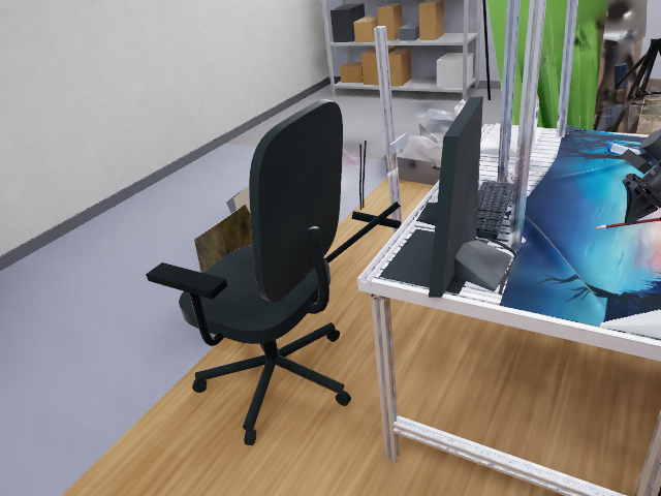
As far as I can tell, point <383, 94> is 2.37 m from the camera.
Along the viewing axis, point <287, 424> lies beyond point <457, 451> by 0.36 m.
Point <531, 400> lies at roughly 1.91 m from the camera.
